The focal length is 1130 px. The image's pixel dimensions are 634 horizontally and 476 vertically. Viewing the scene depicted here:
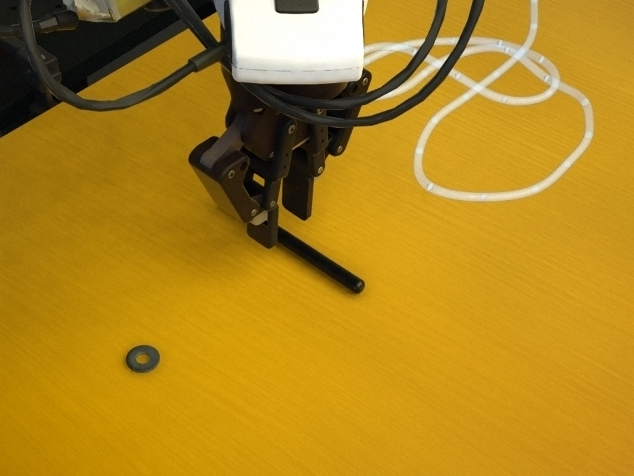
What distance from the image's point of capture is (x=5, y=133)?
0.919 meters

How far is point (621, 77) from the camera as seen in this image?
2.964 feet

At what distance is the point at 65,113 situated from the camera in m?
0.846

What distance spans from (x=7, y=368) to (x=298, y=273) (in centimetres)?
19.2

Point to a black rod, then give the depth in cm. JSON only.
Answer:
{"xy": [305, 255], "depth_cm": 74.1}

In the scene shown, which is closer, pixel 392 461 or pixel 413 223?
pixel 392 461

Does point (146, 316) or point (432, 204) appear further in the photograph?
point (432, 204)

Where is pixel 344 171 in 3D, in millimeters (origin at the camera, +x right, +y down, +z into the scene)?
(20, -48, 812)

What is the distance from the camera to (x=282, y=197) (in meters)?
0.749

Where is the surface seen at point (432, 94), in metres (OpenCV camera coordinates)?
(0.090, -0.111, 0.879)

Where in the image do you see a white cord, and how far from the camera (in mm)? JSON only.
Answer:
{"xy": [517, 56], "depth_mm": 898}

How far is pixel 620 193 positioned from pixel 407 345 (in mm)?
215

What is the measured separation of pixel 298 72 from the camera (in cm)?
54.2

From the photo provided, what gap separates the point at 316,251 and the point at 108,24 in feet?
1.013

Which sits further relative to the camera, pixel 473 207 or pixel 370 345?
pixel 473 207

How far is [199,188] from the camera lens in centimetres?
79.4

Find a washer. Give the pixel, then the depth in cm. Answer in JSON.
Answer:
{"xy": [154, 357], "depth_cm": 68.4}

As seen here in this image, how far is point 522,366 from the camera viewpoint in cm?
69.3

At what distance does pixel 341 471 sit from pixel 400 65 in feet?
1.256

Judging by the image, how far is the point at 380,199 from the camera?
793 mm
